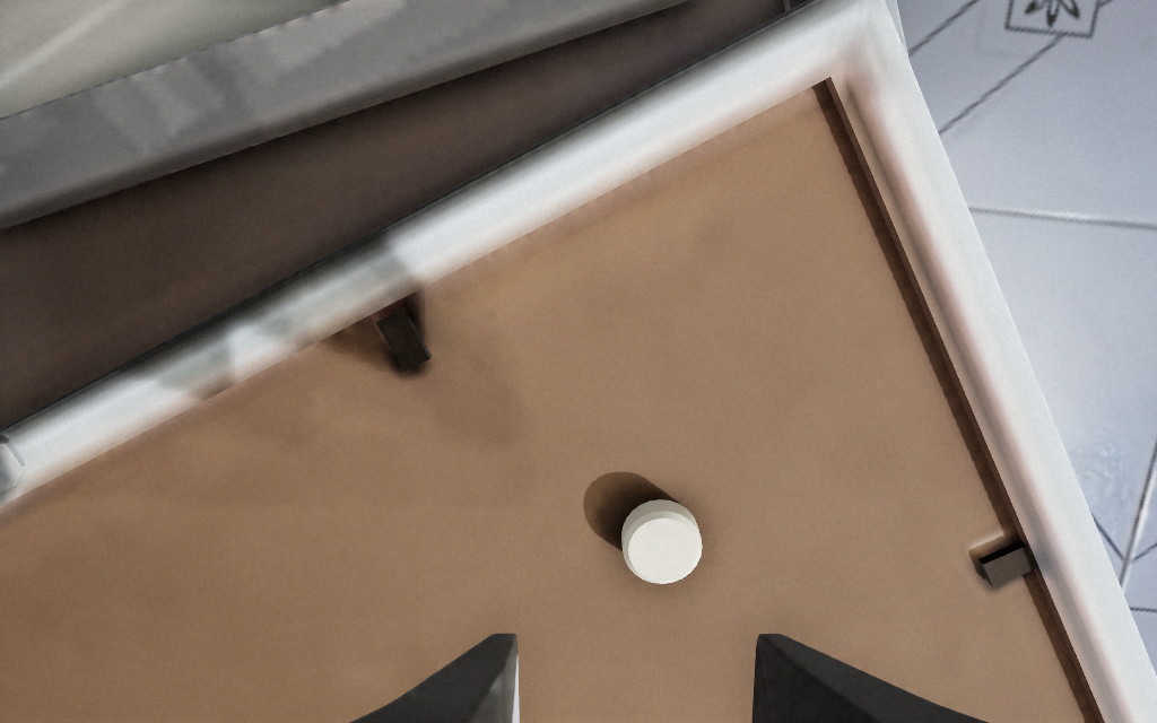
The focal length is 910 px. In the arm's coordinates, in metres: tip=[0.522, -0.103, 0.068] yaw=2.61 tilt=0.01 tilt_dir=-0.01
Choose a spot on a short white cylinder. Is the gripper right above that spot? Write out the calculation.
Short white cylinder: pixel (657, 556)
Spot straight below the gripper: (623, 547)
Gap right in the picture: about 0.005 m
Gap up in the picture: about 0.002 m
Picture right, in the arm's axes = (cos(yaw), sin(yaw)) = (cos(2.61), sin(2.61)) = (-0.862, 0.507)
Picture up, in the arm's axes = (-sin(yaw), cos(yaw)) = (-0.507, -0.862)
Move = gap right * picture right + gap up * picture up = 0.005 * (-0.862, 0.507) + 0.002 * (-0.507, -0.862) = (-0.005, 0.001) m
New position = tip + move = (0.522, -0.103) + (-0.005, 0.001) = (0.517, -0.102) m
Length of the move = sqrt((-0.005)^2 + 0.001^2) = 0.005 m
Lined up (within 0.02 m)? 0.005 < 0.02, so yes
